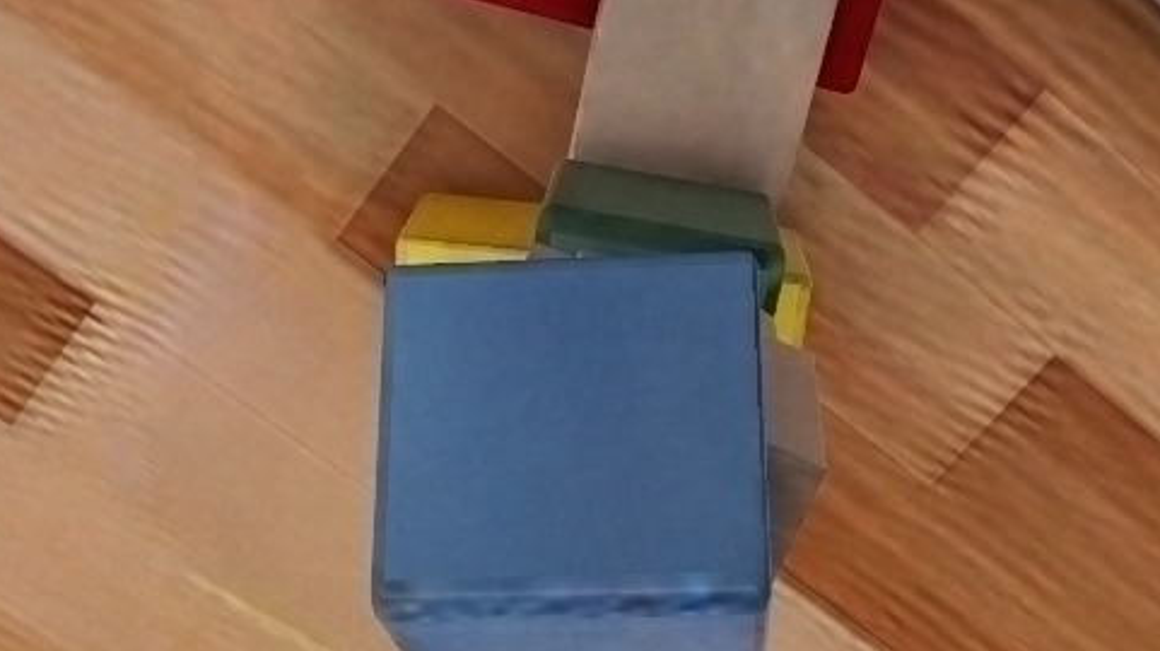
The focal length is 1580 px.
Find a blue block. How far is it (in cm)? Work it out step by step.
Location: (524, 456)
Opposite edges: (376, 486), (766, 475)
Span in pixels = sqrt((766 - 376)^2 + (486 - 475)^2) = 390 px
Physical span ≈ 2.9 cm
Distance = focal length * physical span / span in pixels = 1580 * 2.9 / 390 = 11.7 cm
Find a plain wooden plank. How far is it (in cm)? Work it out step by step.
Location: (727, 61)
Opposite edges: (591, 40), (812, 96)
Span in pixels = sqrt((812 - 591)^2 + (96 - 40)^2) = 228 px
Physical span ≈ 2.9 cm
Distance = focal length * physical span / span in pixels = 1580 * 2.9 / 228 = 20.1 cm
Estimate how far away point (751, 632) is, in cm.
12.0
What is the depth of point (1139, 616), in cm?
28.0
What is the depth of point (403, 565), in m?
0.116
